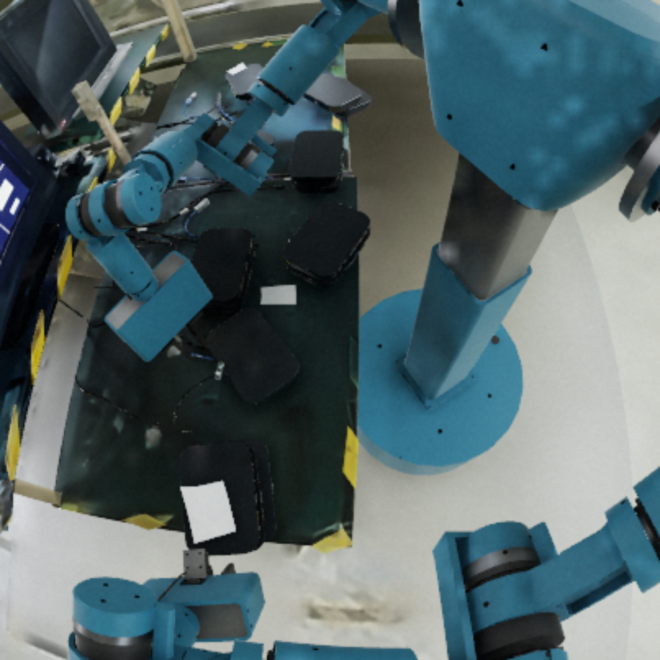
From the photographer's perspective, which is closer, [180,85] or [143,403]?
[143,403]

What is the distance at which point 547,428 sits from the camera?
4.526 ft

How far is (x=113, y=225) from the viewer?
408 mm

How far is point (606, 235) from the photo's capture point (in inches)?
68.36

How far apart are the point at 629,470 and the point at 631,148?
57.98 inches

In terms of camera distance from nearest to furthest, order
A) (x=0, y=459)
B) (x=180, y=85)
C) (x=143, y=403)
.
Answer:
(x=0, y=459) → (x=143, y=403) → (x=180, y=85)

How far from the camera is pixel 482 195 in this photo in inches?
20.77

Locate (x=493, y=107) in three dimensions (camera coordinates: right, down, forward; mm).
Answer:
(169, -226, 370)

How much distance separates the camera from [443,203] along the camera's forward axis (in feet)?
6.057

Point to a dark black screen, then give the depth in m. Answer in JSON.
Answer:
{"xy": [33, 46], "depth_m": 0.690}

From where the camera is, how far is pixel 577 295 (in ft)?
5.262

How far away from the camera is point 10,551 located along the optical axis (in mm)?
1251

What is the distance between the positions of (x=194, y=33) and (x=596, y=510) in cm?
244.8

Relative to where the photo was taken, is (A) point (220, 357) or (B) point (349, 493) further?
(A) point (220, 357)

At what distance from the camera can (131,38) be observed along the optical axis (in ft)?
3.623

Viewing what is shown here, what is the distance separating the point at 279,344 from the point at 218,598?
1.439ft

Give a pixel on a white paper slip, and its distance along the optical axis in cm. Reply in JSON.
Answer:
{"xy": [208, 505], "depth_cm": 54.1}

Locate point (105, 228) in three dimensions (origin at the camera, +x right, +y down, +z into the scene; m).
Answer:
(-0.239, -0.113, 0.403)

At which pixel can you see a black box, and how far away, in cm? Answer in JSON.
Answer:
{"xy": [325, 235], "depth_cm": 76.6}

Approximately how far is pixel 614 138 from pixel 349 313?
21.14 inches
